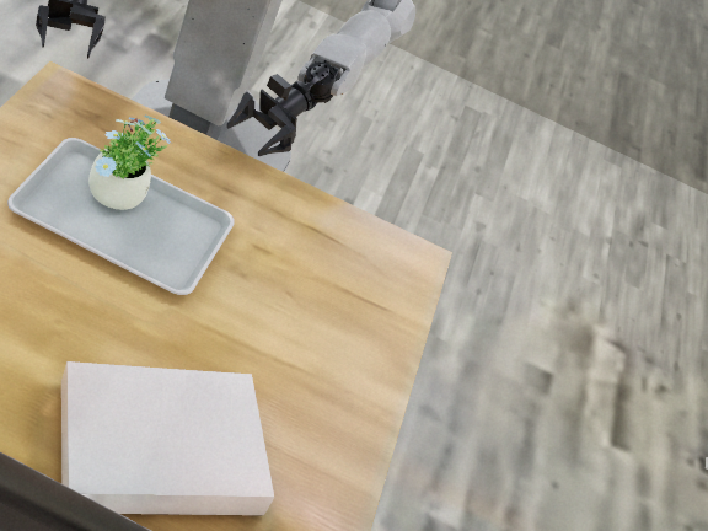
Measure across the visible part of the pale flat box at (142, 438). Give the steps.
True size ≈ 32.7 cm
Opposite edges: (61, 436), (264, 443)
Size in the image = √((264 - 61)² + (443 - 436)²) = 203 px
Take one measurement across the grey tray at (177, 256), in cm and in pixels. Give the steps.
True size ≈ 39.0 cm
Opposite edges: (34, 169), (212, 258)
Size in the image = √((212 - 34)² + (258 - 169)²) = 199 px
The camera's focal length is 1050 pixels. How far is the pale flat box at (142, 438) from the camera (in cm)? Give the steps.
Distance from the camera = focal length × true size / size in the image = 1050 × 32.7 / 203 = 169.1 cm
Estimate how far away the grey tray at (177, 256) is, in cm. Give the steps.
Distance from the camera = focal length × true size / size in the image = 1050 × 39.0 / 199 = 205.8 cm
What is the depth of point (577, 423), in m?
3.140
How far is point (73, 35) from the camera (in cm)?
377.6
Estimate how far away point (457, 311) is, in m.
3.336
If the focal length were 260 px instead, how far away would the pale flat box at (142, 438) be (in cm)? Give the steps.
Distance from the camera = focal length × true size / size in the image = 260 × 32.7 / 203 = 41.9 cm
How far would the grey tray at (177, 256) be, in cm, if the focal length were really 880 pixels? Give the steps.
Distance from the camera = focal length × true size / size in the image = 880 × 39.0 / 199 = 172.5 cm
